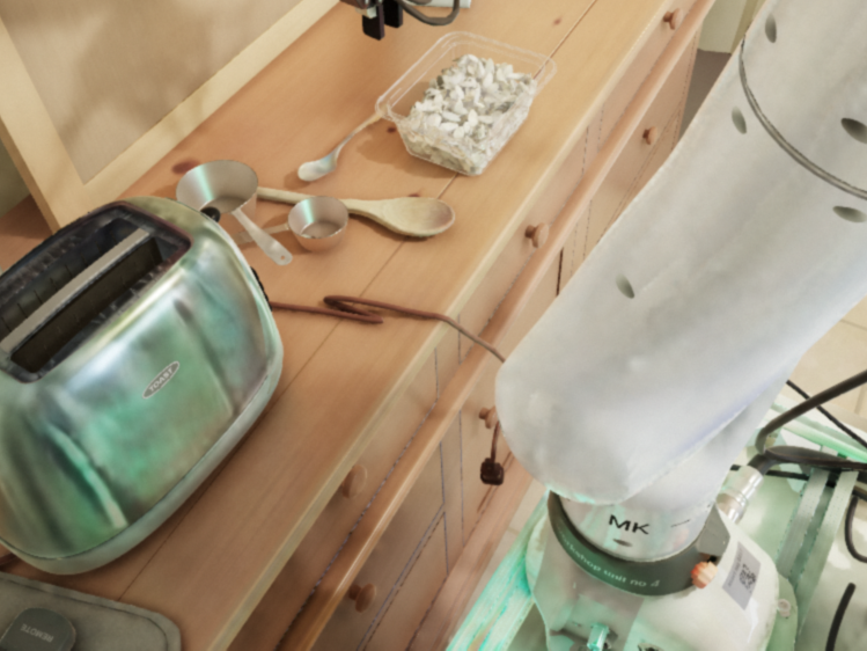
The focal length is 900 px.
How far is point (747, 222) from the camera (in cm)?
36.7
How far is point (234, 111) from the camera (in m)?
1.06
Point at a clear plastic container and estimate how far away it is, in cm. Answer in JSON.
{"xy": [389, 105], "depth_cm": 96.2}
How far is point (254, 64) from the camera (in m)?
1.10
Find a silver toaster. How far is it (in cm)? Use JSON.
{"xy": [94, 375], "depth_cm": 59.6}
